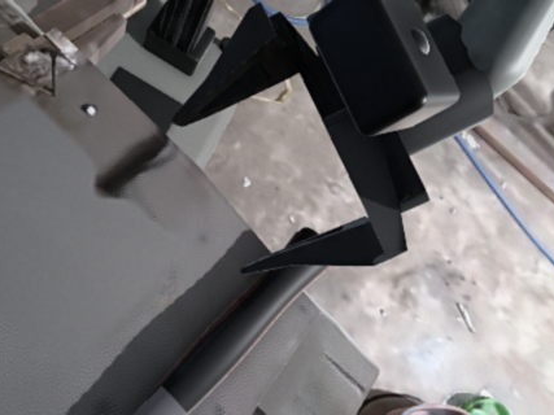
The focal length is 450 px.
<question>Between the ball peen hammer @ (183,388) and the surface at (415,69), how far is it?
[A] 25.3 cm
[B] 52.2 cm
[C] 5.9 cm
[D] 12.2 cm</question>
<answer>[A] 25.3 cm</answer>
<question>Calculate the distance from the surface at (205,121) to the surface at (546,11).
[A] 322.1 cm
[B] 113.6 cm
[C] 160.8 cm
[D] 227.6 cm</question>
<answer>[B] 113.6 cm</answer>
<question>Find the distance between the surface at (546,11) and the camera.
[A] 18.8 cm
[B] 126.5 cm
[C] 67.0 cm
[D] 35.5 cm</question>
<answer>[A] 18.8 cm</answer>
<question>Please estimate how far the surface at (187,47) lies from the surface at (483,411).
[A] 154.6 cm
[B] 108.8 cm
[C] 219.7 cm
[D] 76.5 cm</question>
<answer>[A] 154.6 cm</answer>
<question>Of the surface at (415,69) and the ball peen hammer @ (183,388), is the latter farther from the camera?
[A] Yes
[B] No</question>
<answer>[A] Yes</answer>
